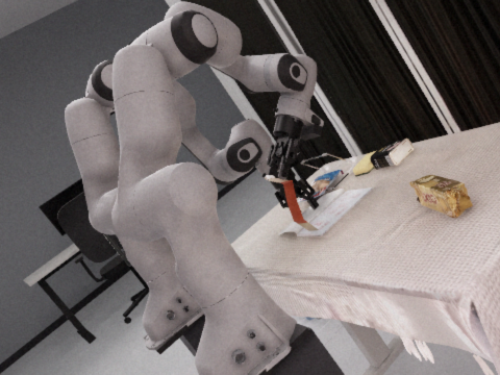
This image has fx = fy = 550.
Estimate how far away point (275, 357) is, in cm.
96.1
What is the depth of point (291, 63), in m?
1.384
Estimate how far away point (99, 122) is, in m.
1.377
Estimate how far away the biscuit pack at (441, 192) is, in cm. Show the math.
Actual size ≈ 7.4 cm
Edge pixels: (434, 210), (447, 178)
Size in the image = sqrt((447 - 434)^2 + (210 - 178)^2) = 35 px
Distance = focal length * actual size / size in the image = 550 * 7.4 / 35 = 116.3 cm
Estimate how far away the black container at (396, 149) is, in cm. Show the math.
Actual size ≈ 12.7 cm
Edge pixels: (374, 167), (409, 139)
Size in the image = sqrt((409 - 374)^2 + (167 - 139)^2) = 45 px
Distance = focal length * actual size / size in the image = 550 * 12.7 / 45 = 155.2 cm
